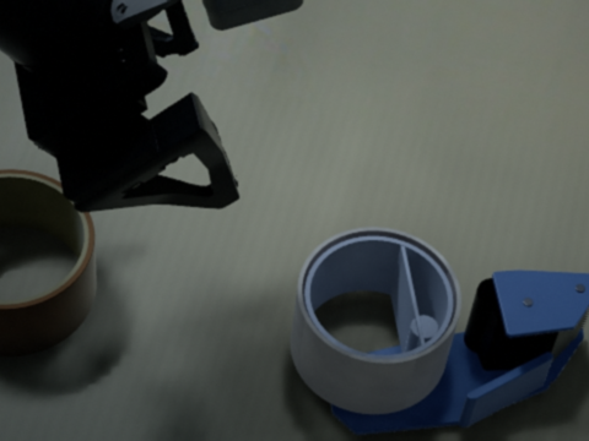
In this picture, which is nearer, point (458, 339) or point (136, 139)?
point (136, 139)

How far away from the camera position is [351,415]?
2.823 feet

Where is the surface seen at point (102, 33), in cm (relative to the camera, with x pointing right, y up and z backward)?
(-8.0, 7.8, -72.1)

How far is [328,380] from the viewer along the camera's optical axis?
2.787ft

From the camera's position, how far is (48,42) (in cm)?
71.1

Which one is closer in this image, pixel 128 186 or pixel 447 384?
pixel 128 186

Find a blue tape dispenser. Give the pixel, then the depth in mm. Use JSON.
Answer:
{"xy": [546, 325], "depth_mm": 843}

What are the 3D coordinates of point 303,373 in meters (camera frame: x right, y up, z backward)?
(0.005, -0.076, -0.866)

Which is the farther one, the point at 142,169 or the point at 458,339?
the point at 458,339

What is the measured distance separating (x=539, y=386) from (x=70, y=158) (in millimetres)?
281

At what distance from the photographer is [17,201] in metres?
0.902

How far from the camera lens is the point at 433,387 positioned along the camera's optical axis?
34.32 inches

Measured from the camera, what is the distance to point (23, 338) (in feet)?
2.820

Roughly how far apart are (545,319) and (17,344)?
260 millimetres

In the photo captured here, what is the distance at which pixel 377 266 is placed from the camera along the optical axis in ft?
2.913

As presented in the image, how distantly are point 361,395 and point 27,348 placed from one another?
16.8cm

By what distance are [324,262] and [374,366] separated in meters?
0.066

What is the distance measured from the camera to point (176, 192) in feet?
2.510
